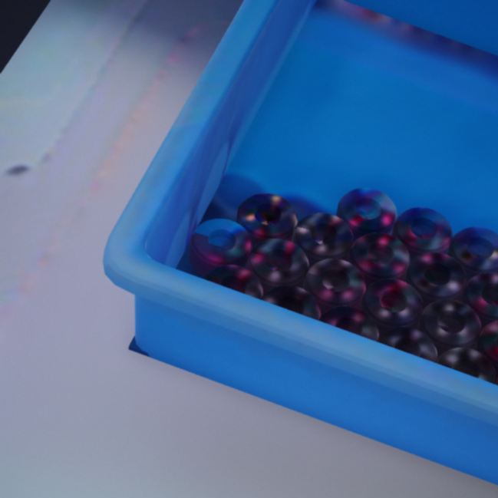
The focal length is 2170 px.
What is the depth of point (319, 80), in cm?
135.2
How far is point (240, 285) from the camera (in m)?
1.225
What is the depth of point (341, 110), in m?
1.338
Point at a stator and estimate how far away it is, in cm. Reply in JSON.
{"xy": [226, 242], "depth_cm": 124.5}
